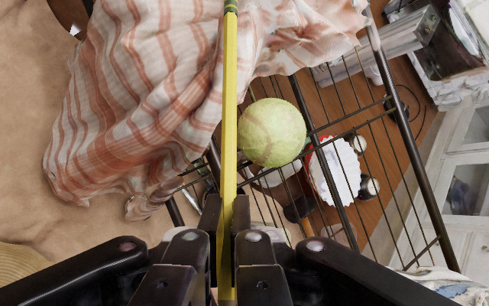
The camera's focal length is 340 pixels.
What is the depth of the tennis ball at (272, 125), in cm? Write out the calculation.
Real span ≈ 6.2 cm
Endpoints: (272, 97), (272, 167)
Apparent span = 167 - 97 = 70 px
Distance = focal length * real span / apparent span = 340 * 6.2 / 70 = 30.1 cm
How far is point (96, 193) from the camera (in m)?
0.459
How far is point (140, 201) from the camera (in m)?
0.575
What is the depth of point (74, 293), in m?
0.087
